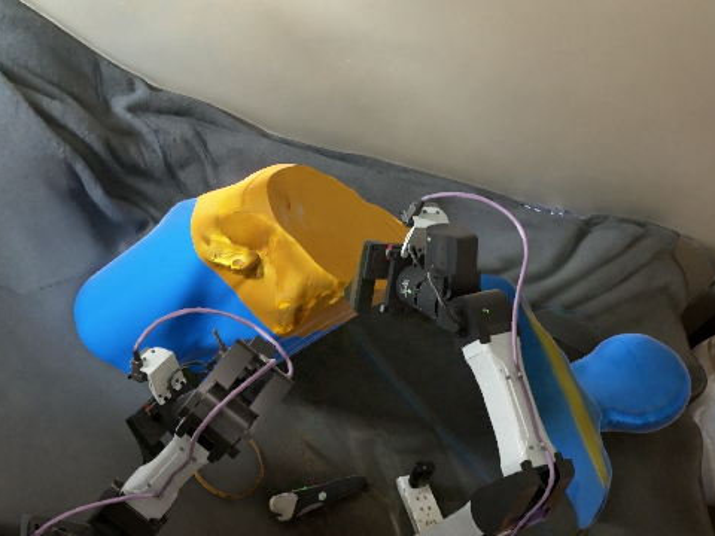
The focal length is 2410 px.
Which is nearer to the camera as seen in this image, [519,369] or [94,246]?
[519,369]

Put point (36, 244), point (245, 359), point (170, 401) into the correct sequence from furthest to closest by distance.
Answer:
point (36, 244) > point (170, 401) > point (245, 359)

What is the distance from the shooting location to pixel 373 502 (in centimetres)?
368.6

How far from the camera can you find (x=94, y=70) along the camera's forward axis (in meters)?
3.721

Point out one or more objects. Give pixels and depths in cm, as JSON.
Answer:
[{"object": "white power strip", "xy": [416, 502], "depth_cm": 369.5}]

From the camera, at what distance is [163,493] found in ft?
10.187

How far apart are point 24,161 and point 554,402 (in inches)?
36.03

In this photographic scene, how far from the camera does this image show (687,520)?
398.7cm

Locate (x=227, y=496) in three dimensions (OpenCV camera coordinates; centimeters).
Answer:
(-19.3, 33.8, 356.4)

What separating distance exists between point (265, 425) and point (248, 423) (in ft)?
2.271

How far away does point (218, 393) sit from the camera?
117.29 inches

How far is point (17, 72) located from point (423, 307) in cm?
80.2

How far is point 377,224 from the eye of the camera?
3568 millimetres

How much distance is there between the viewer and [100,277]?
3.586 metres

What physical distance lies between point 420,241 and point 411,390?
62.7 cm

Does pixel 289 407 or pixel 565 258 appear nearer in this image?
pixel 289 407

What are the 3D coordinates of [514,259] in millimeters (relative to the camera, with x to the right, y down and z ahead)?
(264, -14, 4033)

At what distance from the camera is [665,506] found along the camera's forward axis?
13.045 feet
